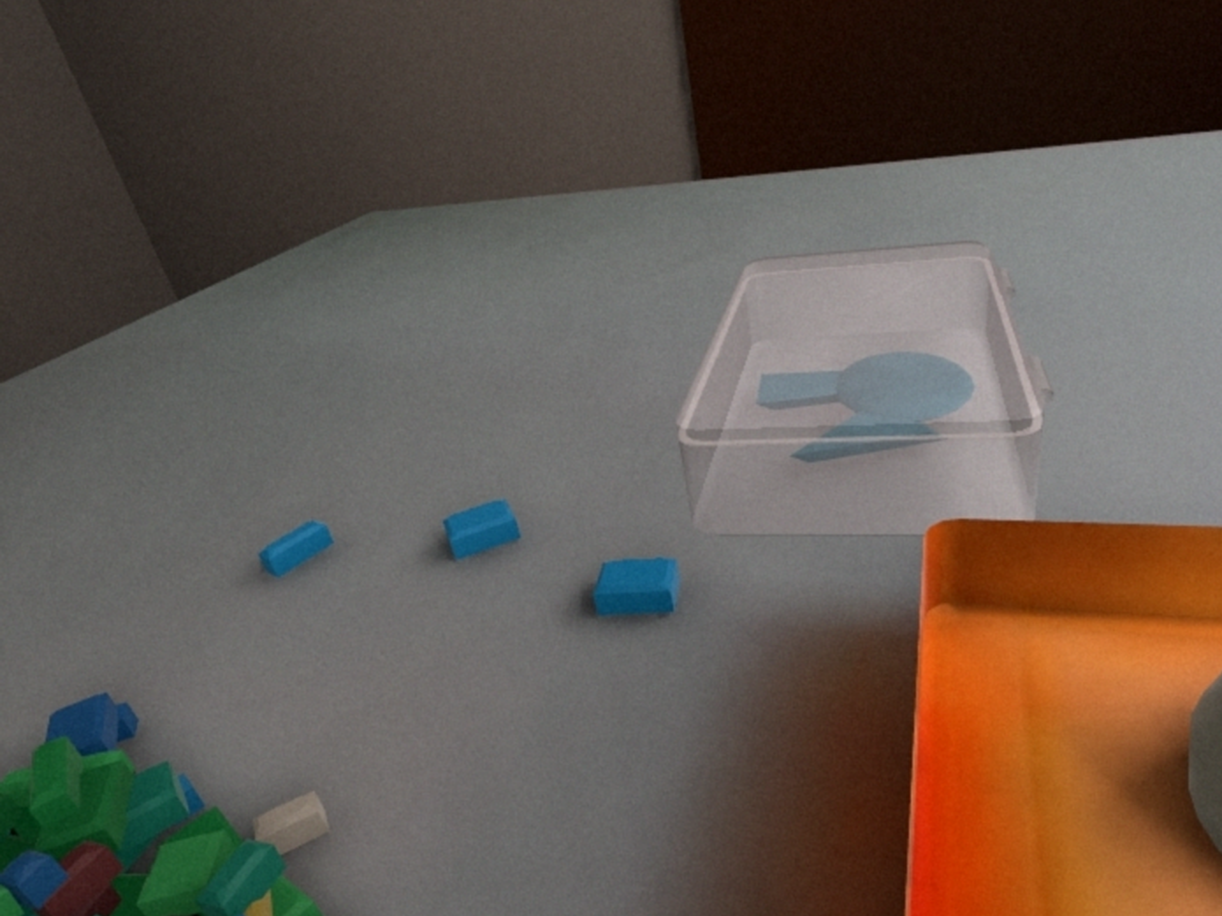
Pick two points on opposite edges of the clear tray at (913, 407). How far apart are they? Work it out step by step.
Physical size ≈ 6.6 cm
Opposite edges: (678, 409), (1047, 379)
Size in the image = √((1047 − 678)² + (409 − 379)²) = 370 px
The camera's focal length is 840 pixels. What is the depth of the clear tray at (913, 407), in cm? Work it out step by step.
Distance from the camera = focal length × physical size / size in the image = 840 × 6.6 / 370 = 15.0 cm
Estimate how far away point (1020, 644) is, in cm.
12.5
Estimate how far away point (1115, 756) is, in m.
0.106
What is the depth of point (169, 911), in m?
0.102
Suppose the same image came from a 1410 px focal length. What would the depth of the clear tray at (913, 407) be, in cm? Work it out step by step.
Distance from the camera = focal length × physical size / size in the image = 1410 × 6.6 / 370 = 25.2 cm
